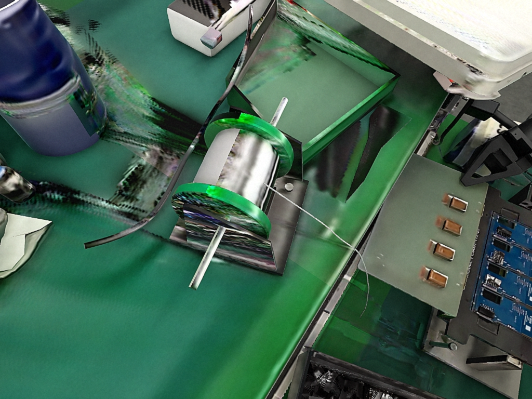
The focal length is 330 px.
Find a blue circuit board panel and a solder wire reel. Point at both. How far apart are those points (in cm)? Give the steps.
Blue circuit board panel: pixel (513, 305), depth ≈ 48.2 cm
Solder wire reel: pixel (251, 157), depth ≈ 21.1 cm
Difference in the image plane ≈ 41.3 cm
Depth difference = 48.2 - 21.1 = 27.1 cm
Total distance = √(difference in the image plane² + depth difference²) = √(41.3² + 27.1²) = 49.4 cm
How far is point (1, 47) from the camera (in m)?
0.20
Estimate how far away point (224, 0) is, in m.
0.34
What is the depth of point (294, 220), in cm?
25.8
